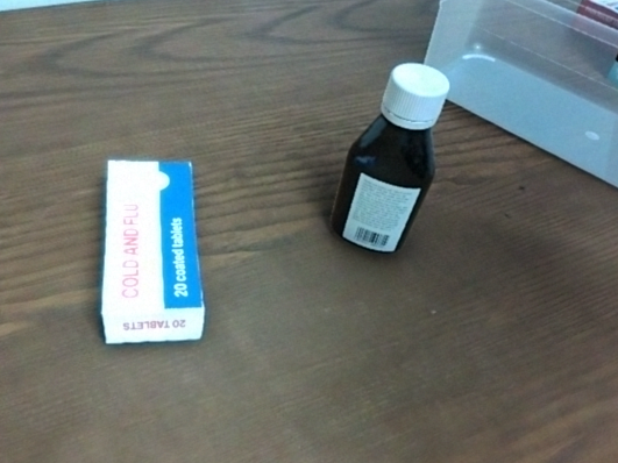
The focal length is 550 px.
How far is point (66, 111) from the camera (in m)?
0.414
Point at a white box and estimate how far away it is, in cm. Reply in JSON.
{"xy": [151, 243], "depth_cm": 30.0}
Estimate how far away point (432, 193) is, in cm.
39.8
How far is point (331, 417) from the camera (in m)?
0.278
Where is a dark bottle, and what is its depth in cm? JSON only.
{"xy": [392, 179], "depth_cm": 30.5}
